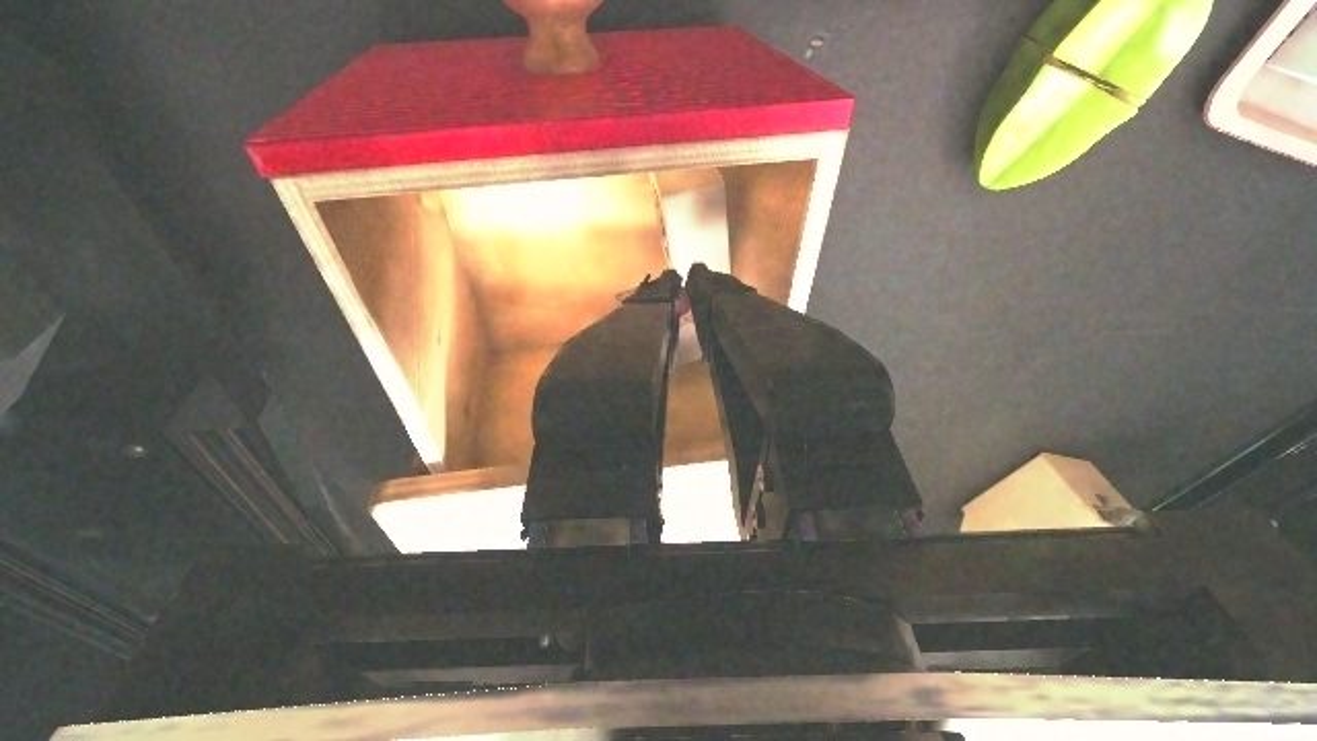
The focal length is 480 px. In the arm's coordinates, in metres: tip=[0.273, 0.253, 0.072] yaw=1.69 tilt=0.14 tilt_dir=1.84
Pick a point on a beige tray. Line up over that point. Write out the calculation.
Beige tray: at (1289, 108)
Going straight down, the gripper lands at: (669, 239)
Gap right in the picture ~ 0.293 m
Gap up in the picture ~ 0.006 m
Picture right, in the arm's axes = (cos(yaw), sin(yaw)) = (cos(1.69), sin(1.69)) = (-0.119, 0.993)
Picture up, in the arm's axes = (-sin(yaw), cos(yaw)) = (-0.993, -0.119)
Move = gap right * picture right + gap up * picture up = 0.293 * (-0.119, 0.993) + 0.006 * (-0.993, -0.119) = (-0.041, 0.290) m
New position = tip + move = (0.273, 0.253) + (-0.041, 0.290) = (0.232, 0.543) m
Distance to move = sqrt((-0.041)**2 + 0.290**2) = 0.293 m
Lined up before moving (within 0.02 m)? 0.293 >= 0.02, so no
